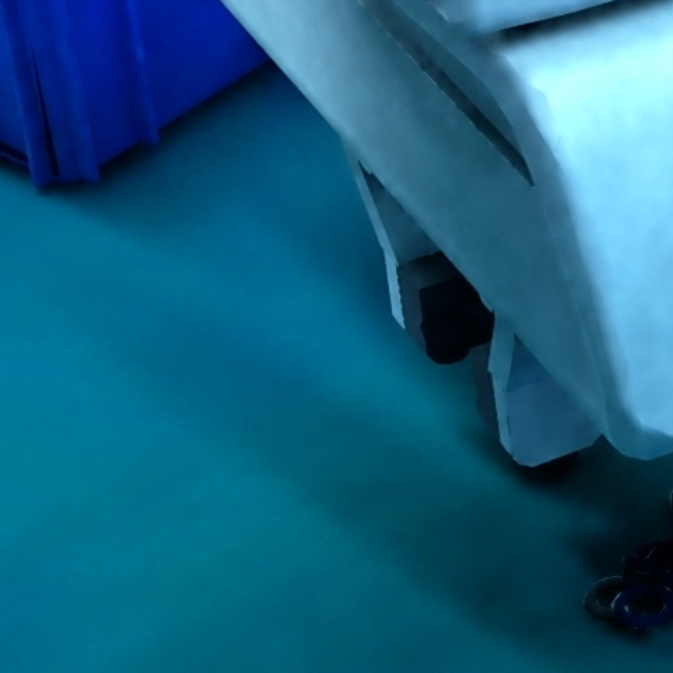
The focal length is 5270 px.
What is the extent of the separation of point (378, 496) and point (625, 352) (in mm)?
141

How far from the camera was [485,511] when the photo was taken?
3.027 ft

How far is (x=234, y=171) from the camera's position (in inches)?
40.32

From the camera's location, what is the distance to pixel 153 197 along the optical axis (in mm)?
1020

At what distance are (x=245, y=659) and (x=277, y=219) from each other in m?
0.14

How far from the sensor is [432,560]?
0.91 metres

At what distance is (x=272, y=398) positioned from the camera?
960mm

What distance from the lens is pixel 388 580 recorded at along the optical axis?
91.0 centimetres

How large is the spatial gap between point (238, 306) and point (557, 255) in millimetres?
181

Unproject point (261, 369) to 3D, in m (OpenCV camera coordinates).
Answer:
(-0.014, 0.006, 0.968)

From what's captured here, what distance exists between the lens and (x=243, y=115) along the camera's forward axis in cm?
104.0

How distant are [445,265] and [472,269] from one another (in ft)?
0.23

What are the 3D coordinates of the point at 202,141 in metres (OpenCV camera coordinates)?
(-0.026, -0.038, 1.034)

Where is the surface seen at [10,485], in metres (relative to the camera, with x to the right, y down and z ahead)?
(-0.059, 0.027, 0.948)

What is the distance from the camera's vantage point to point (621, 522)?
36.01 inches

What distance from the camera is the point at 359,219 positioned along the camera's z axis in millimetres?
1004
